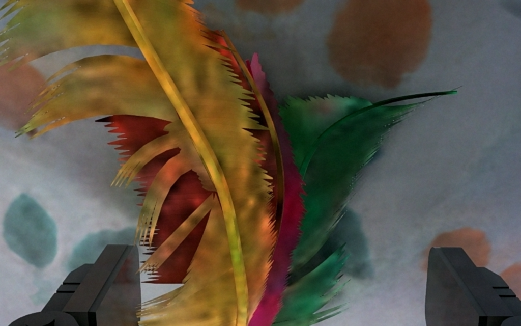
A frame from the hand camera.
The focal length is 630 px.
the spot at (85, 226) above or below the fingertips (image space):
above
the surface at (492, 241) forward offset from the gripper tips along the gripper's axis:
44 mm
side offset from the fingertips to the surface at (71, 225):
left 66 mm
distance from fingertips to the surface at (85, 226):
74 mm
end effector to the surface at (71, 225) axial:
40 mm
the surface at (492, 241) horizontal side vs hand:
right
